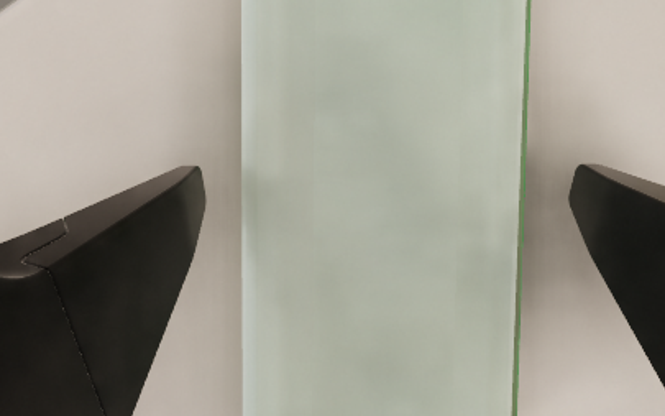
distance the spot at column 321, row 408 to the green rectangular block at column 360, row 379 (cm) ... 1.1
the green rectangular block at column 360, row 379 camera range (cm) ... 10.7
the spot at column 426, row 147 farther than the spot at column 13, row 372 by (cm) ... 4.4
camera-to-spot at column 321, row 408 distance (cm) ... 10.8
distance from camera to the spot at column 409, row 132 (cm) ... 10.2
the spot at column 271, row 69 distance from viewpoint (cm) ... 10.1
